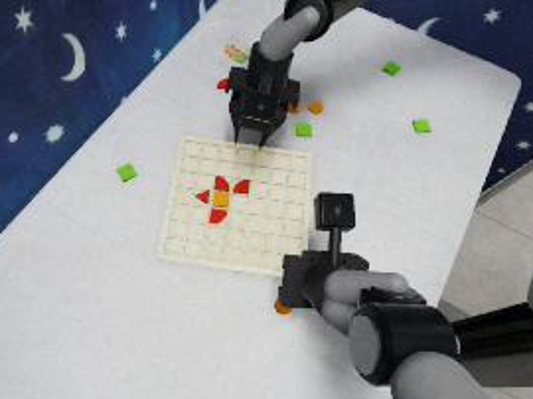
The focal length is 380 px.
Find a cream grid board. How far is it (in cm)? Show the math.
Pixel: (269, 214)
Edge pixels: (170, 197), (309, 217)
Apparent size = √((309 − 170)² + (217 − 197)²) = 140 px
Physical size ≈ 22.0 cm
Depth = focal length × physical size ÷ apparent size = 380 × 22.0 ÷ 140 = 59.7 cm
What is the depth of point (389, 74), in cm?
71.3
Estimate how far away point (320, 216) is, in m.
0.42
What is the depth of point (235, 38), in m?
0.73
